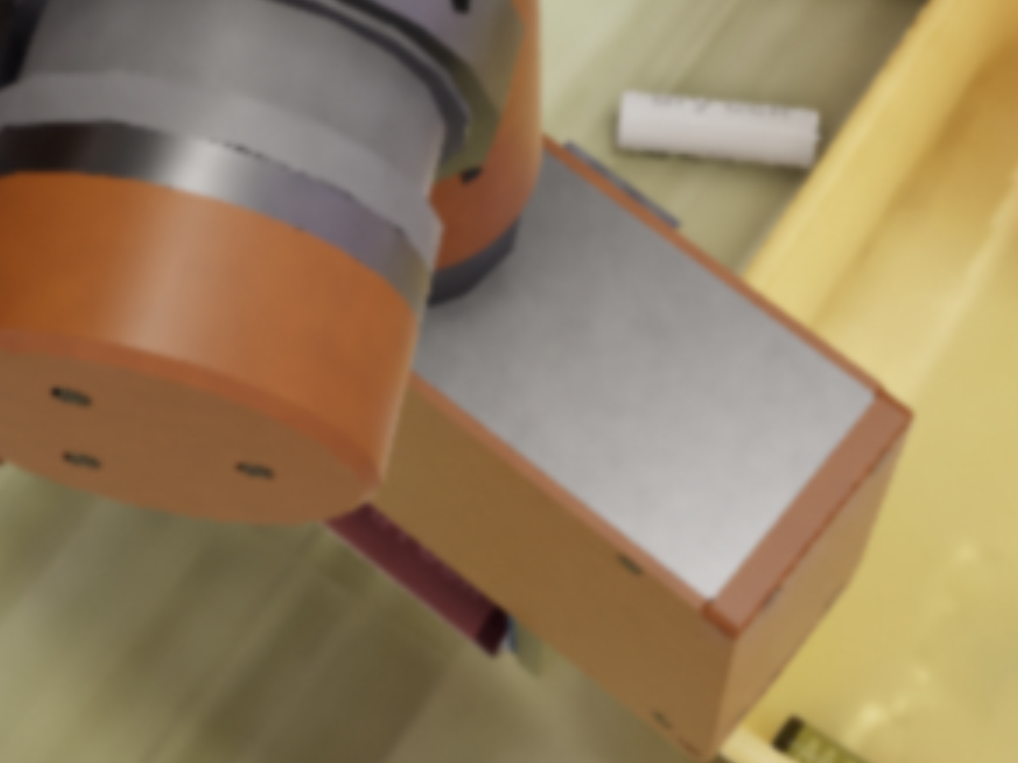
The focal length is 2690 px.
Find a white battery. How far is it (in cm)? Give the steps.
Pixel: (795, 145)
Edges: (619, 119), (817, 139)
Size in the image = sqrt((817 - 619)^2 + (139 - 119)^2) = 199 px
Real size: about 5.0 cm
Depth = focal length * real size / size in the image = 2690 * 5.0 / 199 = 67.6 cm
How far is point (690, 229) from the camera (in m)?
0.677
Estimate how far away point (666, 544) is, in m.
0.383
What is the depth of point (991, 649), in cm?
63.4
